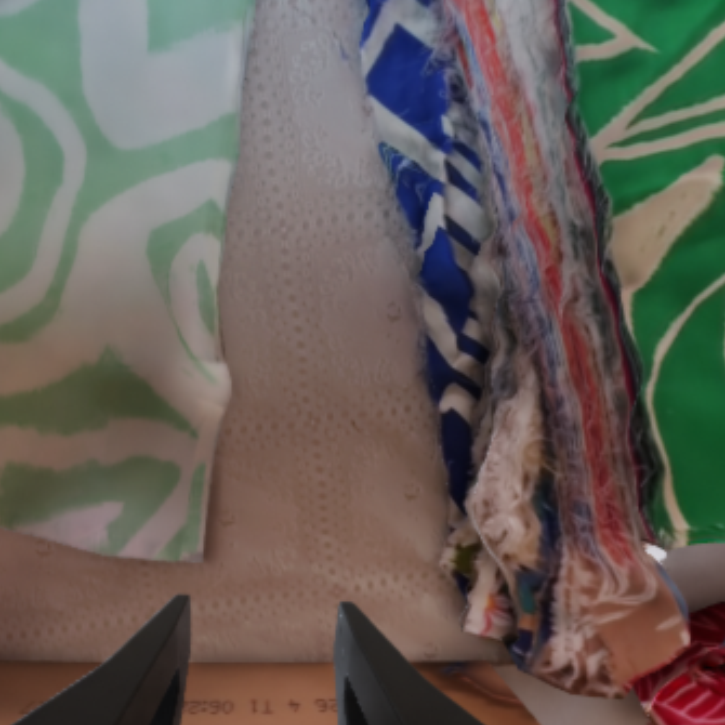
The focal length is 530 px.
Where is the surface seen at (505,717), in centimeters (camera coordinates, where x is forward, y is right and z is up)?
(30.6, 8.2, -21.5)

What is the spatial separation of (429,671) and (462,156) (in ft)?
1.07

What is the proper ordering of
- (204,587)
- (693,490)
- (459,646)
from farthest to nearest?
1. (459,646)
2. (204,587)
3. (693,490)

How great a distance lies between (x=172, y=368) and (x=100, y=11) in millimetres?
199

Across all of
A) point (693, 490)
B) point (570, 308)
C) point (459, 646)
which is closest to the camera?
point (693, 490)

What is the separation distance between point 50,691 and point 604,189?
1.314ft

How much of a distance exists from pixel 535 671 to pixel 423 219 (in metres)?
0.29

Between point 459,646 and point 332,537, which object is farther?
point 459,646

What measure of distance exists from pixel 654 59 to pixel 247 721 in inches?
14.52

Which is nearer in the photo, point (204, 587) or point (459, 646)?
point (204, 587)

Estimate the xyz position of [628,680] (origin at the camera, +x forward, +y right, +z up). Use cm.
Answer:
(31.3, 14.8, -18.7)

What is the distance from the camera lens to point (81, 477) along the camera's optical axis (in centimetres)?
30.6

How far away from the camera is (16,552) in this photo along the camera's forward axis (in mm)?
300

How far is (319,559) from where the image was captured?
1.135 ft

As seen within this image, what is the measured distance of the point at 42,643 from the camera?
304 mm

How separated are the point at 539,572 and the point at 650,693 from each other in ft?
0.47

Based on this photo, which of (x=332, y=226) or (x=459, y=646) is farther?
(x=459, y=646)

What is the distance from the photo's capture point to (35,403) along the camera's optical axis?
300 millimetres

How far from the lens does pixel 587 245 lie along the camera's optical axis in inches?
10.84

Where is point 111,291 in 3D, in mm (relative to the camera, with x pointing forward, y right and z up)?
(312, -158, 42)

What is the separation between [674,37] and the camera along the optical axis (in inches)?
10.06

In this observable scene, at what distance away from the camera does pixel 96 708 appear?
5.4cm

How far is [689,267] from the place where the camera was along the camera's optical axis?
26.0 cm
